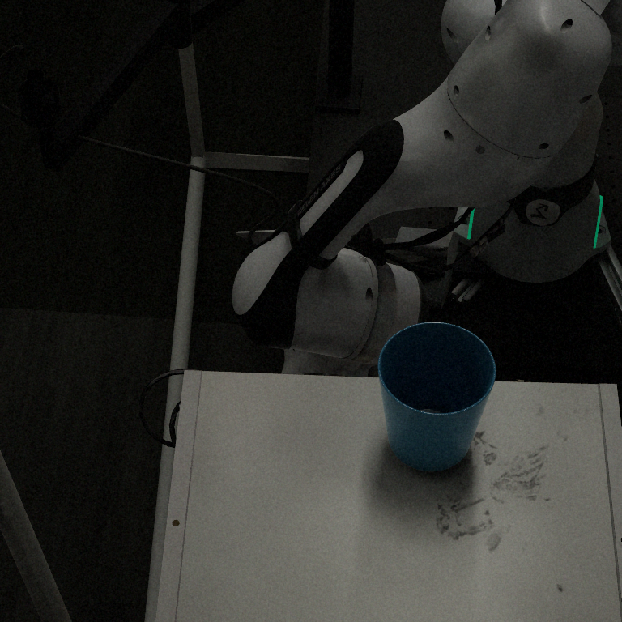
<question>Verify: the surface at column 61, row 148 has smaller depth from the camera than the blue cup at column 452, row 377.</question>
<answer>no</answer>
<question>Verify: the surface at column 171, row 210 has smaller depth from the camera than the surface at column 240, row 538.</question>
<answer>no</answer>
<question>Verify: the surface at column 74, row 357 has smaller depth from the camera than the surface at column 256, row 415.</question>
<answer>no</answer>
<question>Verify: the surface at column 595, row 257 has smaller depth from the camera than the surface at column 198, row 240.</question>
<answer>yes</answer>
